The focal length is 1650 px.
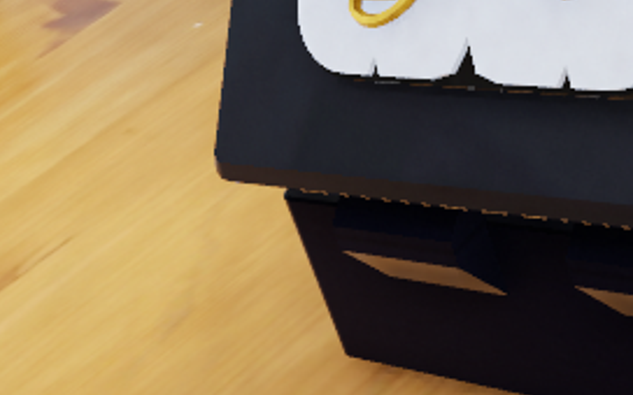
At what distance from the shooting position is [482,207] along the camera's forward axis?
248 millimetres

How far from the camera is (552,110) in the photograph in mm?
237

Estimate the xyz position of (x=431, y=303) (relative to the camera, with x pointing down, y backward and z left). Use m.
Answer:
(0.018, -0.289, -0.020)

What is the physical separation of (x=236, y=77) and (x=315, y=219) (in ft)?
0.103

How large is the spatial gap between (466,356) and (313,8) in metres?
0.069

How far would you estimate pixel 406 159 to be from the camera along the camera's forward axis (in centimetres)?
25.5

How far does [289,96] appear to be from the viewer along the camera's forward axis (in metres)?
0.274

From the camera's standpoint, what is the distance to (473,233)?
266mm

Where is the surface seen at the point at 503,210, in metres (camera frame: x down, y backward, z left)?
(0.002, -0.245, -0.027)

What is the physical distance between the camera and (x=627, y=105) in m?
0.228

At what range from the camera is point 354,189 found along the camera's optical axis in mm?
265

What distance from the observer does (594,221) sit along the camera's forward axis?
234mm

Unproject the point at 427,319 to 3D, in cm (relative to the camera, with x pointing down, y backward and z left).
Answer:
(2.1, -29.2, -1.9)

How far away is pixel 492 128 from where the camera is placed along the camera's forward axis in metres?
0.244
